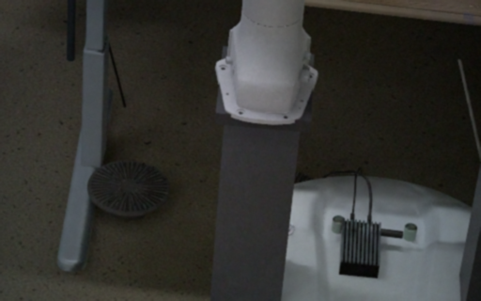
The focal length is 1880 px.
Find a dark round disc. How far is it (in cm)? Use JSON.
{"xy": [122, 190], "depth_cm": 441.4}
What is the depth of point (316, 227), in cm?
392.0
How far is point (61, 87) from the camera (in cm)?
480.4
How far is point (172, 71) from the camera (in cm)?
489.2
